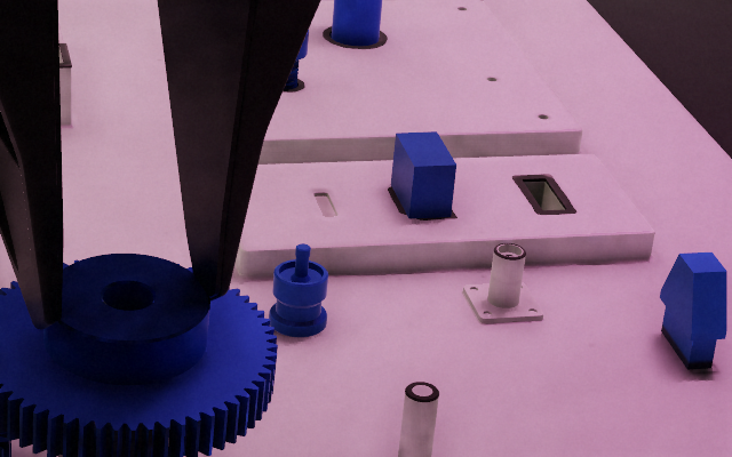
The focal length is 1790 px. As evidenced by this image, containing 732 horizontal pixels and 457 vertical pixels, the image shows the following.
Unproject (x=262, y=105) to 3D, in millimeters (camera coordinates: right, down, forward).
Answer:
(-20, -23, 339)

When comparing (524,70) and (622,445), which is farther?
(524,70)

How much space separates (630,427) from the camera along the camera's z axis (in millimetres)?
426

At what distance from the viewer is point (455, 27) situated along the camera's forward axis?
61.8cm

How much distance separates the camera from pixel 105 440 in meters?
0.34

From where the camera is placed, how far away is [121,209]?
50.0cm

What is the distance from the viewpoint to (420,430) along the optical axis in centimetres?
39.8

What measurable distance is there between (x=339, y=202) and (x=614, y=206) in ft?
0.26

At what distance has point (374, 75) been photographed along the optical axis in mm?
575

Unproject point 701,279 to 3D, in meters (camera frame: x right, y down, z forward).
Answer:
(0.083, 0.013, 0.442)

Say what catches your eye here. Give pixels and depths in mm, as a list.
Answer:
- small blue connector (302, 279): 447 mm
- blue block (692, 328): 443 mm

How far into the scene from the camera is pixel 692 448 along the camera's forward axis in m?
0.42

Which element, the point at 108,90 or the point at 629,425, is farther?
the point at 108,90

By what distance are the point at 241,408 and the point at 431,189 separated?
0.486 ft

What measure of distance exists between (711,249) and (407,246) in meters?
0.09

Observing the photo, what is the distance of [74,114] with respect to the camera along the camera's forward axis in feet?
1.81

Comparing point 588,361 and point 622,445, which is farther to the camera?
point 588,361

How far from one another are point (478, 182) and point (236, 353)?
0.17 meters
